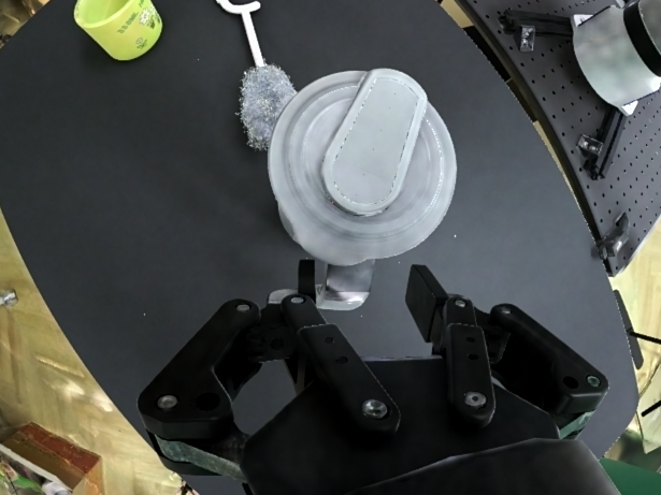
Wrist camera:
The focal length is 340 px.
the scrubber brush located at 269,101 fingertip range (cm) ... 23.3
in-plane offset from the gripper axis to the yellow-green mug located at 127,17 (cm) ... left by 22.5 and up by 21.1
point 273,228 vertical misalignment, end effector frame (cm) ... down by 4.1
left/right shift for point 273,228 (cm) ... left by 6.1
